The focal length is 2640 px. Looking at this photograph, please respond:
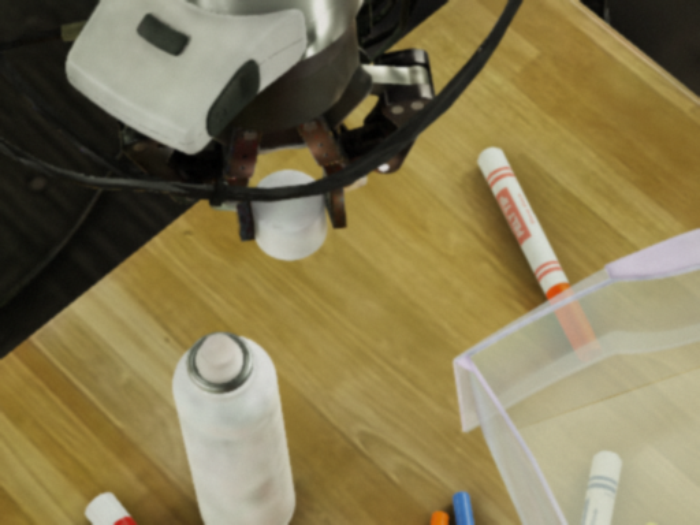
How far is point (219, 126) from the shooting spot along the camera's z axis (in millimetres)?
1021

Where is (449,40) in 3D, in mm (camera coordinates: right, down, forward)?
(56, -126, 1501)

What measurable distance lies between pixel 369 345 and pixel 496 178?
11.8 cm

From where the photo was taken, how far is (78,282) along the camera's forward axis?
7.594ft

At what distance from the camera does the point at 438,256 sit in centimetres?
143.0

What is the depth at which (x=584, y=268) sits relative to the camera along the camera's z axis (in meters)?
1.421

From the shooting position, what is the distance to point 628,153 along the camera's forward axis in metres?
1.456

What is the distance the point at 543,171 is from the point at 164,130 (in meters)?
0.479

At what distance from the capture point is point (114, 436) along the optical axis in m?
1.385

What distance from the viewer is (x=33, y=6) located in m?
2.469

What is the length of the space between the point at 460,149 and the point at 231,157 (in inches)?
13.49

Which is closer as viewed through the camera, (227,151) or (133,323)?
(227,151)

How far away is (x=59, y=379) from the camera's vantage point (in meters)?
1.404

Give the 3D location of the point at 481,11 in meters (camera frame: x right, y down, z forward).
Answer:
(0.075, -0.144, 1.510)

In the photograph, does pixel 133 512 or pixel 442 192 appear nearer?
pixel 133 512

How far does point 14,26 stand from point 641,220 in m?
1.144

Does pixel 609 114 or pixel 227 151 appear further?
pixel 609 114
